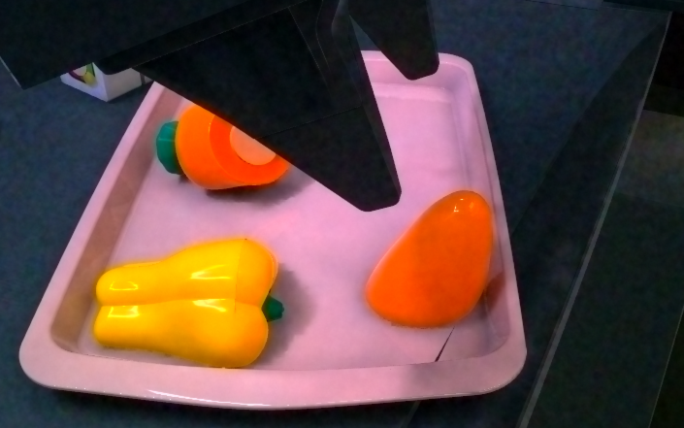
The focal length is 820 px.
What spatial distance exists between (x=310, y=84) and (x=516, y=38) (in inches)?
11.30

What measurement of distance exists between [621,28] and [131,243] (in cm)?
29.5

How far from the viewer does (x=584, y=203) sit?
31.7cm

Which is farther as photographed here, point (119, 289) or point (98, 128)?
point (98, 128)

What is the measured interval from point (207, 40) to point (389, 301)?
115mm

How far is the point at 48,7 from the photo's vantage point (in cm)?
13.1

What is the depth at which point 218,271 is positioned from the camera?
24.6 cm

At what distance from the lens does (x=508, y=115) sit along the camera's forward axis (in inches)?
14.64

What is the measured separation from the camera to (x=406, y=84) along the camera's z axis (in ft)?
1.285

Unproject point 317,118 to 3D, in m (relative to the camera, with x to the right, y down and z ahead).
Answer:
(-0.005, -0.021, 0.185)

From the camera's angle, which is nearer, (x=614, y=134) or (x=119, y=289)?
(x=119, y=289)

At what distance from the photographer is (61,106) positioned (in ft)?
1.281

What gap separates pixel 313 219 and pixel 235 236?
30 millimetres

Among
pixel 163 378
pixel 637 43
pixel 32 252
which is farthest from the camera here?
pixel 637 43

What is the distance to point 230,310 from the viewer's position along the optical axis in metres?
0.242

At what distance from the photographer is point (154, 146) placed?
1.145 feet

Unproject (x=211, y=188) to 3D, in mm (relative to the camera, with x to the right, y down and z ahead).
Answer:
(-50, -10, 317)
